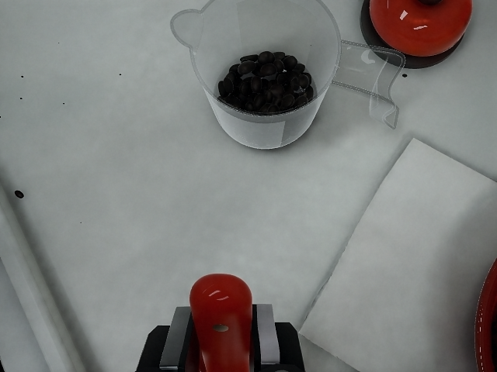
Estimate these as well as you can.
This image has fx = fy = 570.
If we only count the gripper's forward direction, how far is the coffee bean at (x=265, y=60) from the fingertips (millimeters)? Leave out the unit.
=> 215
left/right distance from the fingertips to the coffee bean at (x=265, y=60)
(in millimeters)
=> right by 18
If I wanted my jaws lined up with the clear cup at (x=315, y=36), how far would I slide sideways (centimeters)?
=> right by 4.7
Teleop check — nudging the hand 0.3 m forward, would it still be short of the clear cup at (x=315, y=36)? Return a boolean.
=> false
